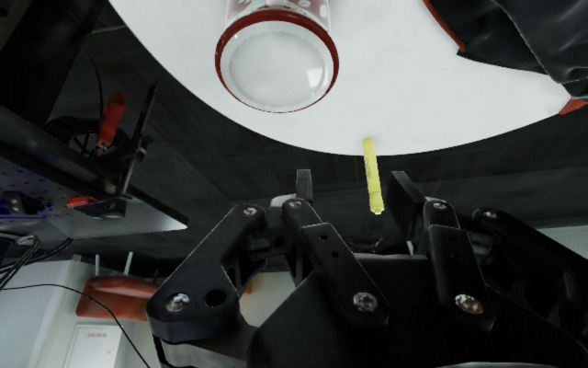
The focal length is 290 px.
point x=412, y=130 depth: 43 centimeters
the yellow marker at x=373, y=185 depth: 41 centimeters
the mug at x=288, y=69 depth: 22 centimeters
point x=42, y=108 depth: 41 centimeters
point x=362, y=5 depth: 27 centimeters
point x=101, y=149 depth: 47 centimeters
